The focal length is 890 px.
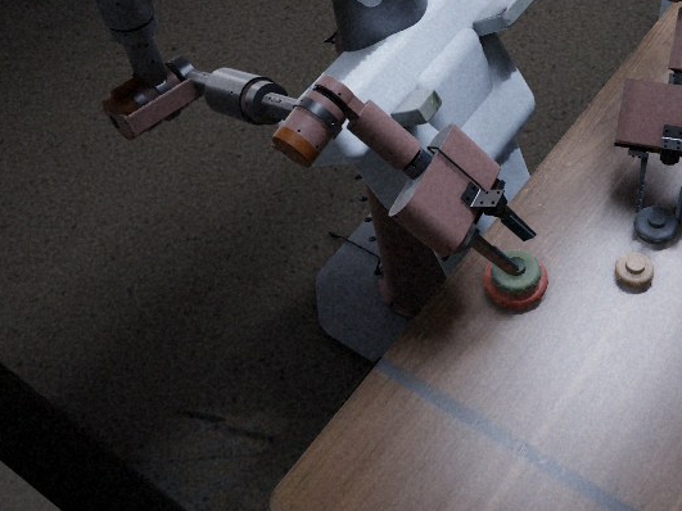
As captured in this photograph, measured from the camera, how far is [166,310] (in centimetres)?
227.9

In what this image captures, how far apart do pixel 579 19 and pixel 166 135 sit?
1.272 metres

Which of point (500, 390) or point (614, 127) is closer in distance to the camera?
point (500, 390)

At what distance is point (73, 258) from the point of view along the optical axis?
7.926 feet

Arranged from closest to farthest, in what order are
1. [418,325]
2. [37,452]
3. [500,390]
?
[500,390] → [418,325] → [37,452]

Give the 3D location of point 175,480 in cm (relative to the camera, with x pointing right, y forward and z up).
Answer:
(-36.0, 201.8, -49.6)

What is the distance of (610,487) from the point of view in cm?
98.5

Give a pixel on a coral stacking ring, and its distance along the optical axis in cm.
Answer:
(525,299), 111.9 cm

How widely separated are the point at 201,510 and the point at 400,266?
67.8 cm

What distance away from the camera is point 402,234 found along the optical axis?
1865 mm

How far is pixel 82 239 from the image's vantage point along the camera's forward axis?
8.031ft

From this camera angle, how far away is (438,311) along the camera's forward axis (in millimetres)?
1150

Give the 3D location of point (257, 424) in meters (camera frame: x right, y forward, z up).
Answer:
(-0.187, 2.062, -0.384)

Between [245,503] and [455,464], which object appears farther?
[245,503]

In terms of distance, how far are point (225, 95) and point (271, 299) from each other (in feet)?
3.826

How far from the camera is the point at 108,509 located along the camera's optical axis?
6.586 feet

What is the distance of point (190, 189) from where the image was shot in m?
2.491

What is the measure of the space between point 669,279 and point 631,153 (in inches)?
6.76
